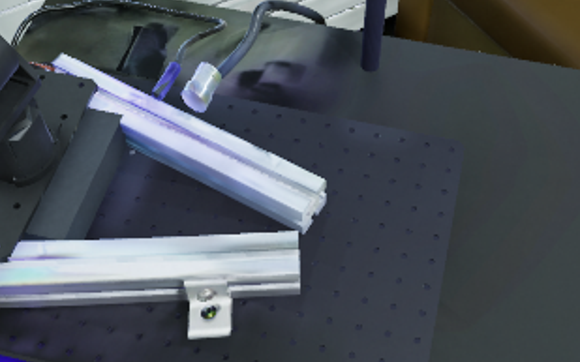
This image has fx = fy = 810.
Q: From the viewpoint of this shot, is the surface at (509, 321) under 51 in away?
A: No B: Yes
A: B
Q: At what distance from the camera does the surface at (376, 312) appear?
A: 57.2 in B: 27.5 in
A: B
Q: Estimate depth: the surface at (282, 186).
A: 156.7 in B: 50.2 in C: 88.7 in D: 28.4 in
A: D
Q: does the surface at (336, 257) exceed 45 in in distance from the camera
A: Yes B: No
A: B
Q: How far does the surface at (336, 167) lie from the point of view of this shot?
A: 30.8 in B: 18.6 in C: 50.9 in
A: A
Q: need distance the surface at (472, 182) to the surface at (509, 321)
A: 5.8 in B: 9.4 in C: 15.3 in
A: A
